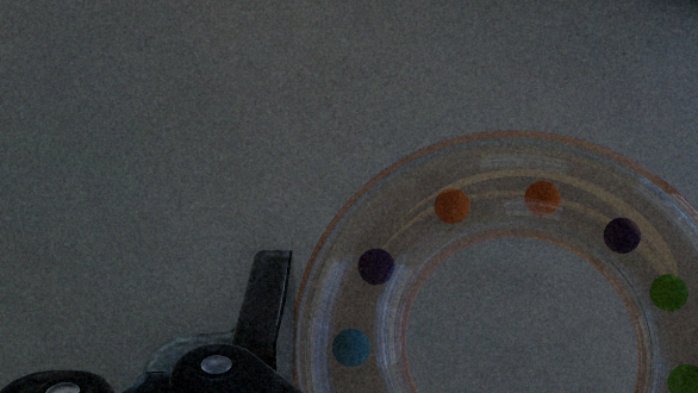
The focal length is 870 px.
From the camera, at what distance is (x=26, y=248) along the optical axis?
197 mm

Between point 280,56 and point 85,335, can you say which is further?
point 280,56

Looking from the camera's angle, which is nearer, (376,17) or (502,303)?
(502,303)

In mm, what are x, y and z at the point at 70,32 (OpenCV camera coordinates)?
(-69, -41, 224)

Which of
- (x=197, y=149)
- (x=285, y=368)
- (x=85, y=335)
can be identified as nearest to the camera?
(x=285, y=368)

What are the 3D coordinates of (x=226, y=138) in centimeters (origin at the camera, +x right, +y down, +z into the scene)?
(-2.9, -1.4, 20.9)

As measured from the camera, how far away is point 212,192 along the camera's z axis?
203 mm

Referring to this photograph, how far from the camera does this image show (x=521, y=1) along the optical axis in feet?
0.747

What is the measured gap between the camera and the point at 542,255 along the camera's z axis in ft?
0.640

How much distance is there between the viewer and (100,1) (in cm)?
22.8

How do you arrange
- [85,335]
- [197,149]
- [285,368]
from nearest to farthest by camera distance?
[285,368]
[85,335]
[197,149]

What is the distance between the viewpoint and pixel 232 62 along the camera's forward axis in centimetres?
21.9

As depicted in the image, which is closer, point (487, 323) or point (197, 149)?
point (487, 323)

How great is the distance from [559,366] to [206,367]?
0.311ft

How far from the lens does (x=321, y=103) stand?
0.701ft

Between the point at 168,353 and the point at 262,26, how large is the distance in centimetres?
11.7

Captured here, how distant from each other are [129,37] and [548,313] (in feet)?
0.403

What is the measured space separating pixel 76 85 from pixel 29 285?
0.170 ft

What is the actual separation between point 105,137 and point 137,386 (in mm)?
101

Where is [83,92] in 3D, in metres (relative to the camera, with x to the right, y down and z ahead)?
(-0.064, -0.025, 0.216)

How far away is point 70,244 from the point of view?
0.647ft

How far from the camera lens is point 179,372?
0.374 feet
